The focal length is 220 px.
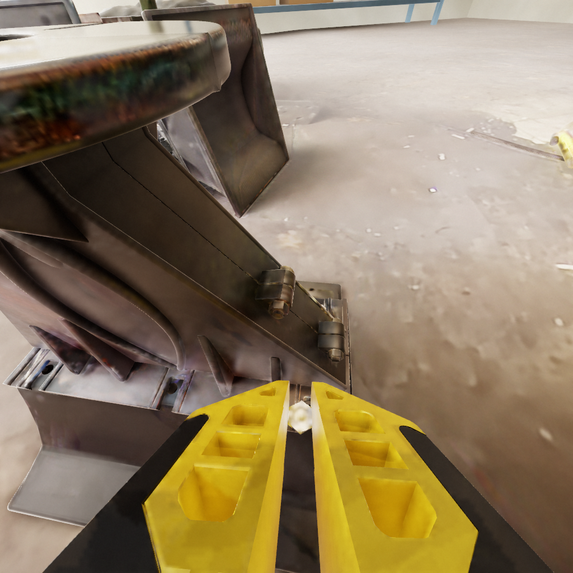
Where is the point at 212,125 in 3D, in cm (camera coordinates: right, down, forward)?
(-12.5, -27.4, 37.8)

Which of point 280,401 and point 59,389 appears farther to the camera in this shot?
point 59,389

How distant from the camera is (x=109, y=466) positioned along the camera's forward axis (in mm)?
163

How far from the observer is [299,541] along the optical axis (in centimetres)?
14.2

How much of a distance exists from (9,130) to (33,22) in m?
0.42

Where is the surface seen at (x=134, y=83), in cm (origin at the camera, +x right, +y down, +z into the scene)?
(-2.1, -2.7, 3.0)

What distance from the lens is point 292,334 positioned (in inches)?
4.20

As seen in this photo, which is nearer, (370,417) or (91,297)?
(370,417)

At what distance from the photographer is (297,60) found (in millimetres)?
1282

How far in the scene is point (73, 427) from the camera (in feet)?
0.52

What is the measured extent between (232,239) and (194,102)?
0.05 m

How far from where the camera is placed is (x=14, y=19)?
23.5 cm

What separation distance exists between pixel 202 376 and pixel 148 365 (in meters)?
0.04

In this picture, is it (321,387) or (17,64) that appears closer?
(17,64)

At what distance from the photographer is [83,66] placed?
0.03 metres

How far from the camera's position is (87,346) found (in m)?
0.12

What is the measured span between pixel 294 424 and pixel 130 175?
10.0cm
